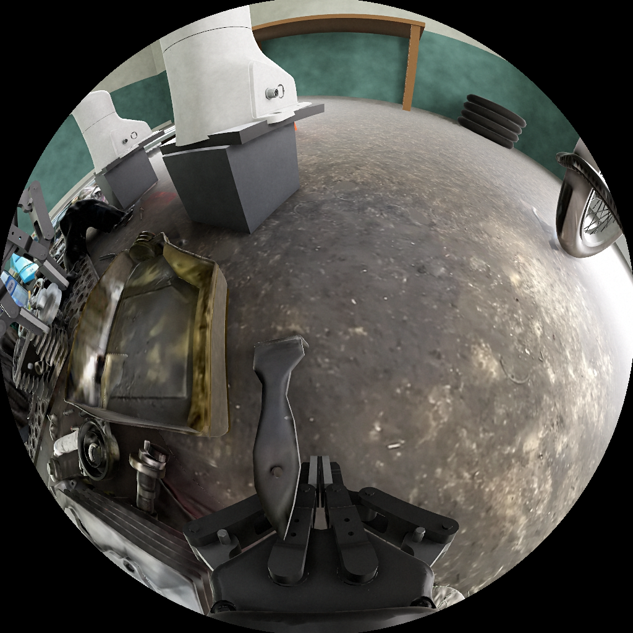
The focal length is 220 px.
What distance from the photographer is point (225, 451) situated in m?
0.157

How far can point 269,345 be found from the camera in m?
0.175

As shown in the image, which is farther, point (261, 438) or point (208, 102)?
point (208, 102)

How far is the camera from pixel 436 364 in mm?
188

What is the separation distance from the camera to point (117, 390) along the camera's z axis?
0.167m

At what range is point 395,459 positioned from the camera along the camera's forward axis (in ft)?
0.491

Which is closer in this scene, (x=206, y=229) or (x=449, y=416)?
(x=449, y=416)

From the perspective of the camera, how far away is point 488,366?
0.596 feet

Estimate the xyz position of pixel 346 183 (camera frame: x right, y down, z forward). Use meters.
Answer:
(0.054, -0.239, 0.345)

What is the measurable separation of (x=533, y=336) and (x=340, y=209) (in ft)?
1.104

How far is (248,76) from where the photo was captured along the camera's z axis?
12.4 centimetres

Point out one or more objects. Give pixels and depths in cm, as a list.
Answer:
- black cloth [100,215]: 30.3 cm
- dark grey handle [290,350]: 16.4 cm
- oil drain pan [131,326]: 20.6 cm
- grey metal shaft [153,469]: 12.0 cm

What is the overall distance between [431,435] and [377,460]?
53mm

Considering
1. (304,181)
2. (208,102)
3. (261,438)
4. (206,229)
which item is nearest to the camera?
(261,438)

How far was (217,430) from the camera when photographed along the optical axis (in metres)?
0.135

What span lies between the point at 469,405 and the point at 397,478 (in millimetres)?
97

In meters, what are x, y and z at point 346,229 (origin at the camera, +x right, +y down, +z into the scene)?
(0.041, -0.117, 0.280)

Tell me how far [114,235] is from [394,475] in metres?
0.661
